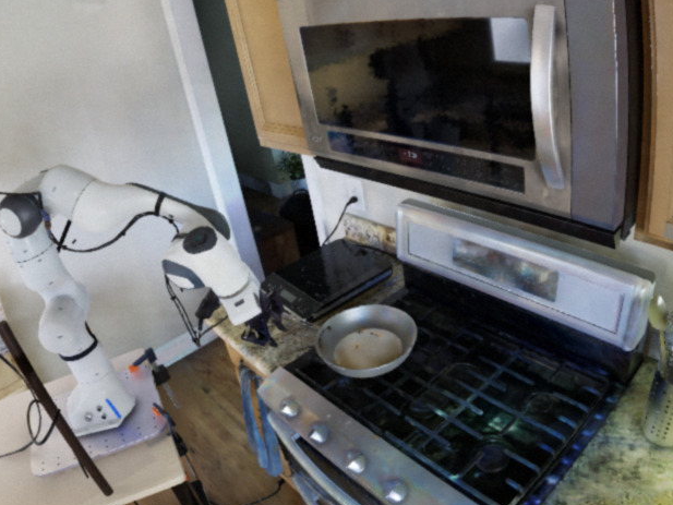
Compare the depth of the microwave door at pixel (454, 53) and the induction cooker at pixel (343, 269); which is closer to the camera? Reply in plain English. The closer one is the microwave door.
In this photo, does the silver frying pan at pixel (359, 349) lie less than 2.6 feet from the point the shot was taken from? no
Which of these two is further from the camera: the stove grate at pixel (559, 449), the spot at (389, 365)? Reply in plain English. The spot at (389, 365) is the more distant one.
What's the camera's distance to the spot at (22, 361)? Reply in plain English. 3.0 feet, roughly.
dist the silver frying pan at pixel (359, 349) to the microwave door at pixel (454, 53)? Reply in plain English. The distance is about 2.7 feet.
